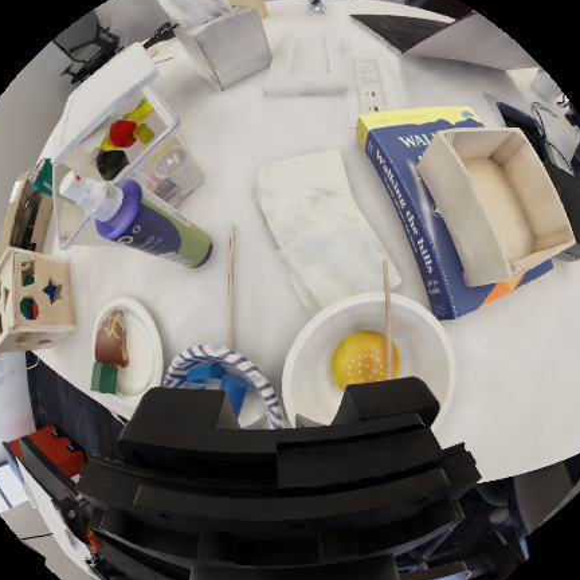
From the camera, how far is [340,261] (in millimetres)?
241

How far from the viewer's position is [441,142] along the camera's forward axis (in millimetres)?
148

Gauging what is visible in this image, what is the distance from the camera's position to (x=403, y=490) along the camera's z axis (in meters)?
0.024

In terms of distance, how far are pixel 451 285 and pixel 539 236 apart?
146mm

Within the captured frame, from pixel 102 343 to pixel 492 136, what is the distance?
0.532 metres

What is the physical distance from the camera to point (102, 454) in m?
1.081

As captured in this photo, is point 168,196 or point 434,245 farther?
point 168,196

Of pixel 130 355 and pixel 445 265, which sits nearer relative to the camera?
pixel 445 265

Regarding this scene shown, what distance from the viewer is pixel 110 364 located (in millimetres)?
266

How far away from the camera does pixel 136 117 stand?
0.312 m

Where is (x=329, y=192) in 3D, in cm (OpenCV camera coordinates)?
(4.3, -10.6, 24.8)

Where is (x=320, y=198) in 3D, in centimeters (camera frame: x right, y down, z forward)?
(3.2, -9.7, 24.3)

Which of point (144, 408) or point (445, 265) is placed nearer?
point (144, 408)

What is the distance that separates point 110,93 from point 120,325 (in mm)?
349

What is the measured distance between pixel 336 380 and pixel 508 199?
285 mm

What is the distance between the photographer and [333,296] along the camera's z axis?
244mm

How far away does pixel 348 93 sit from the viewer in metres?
0.278
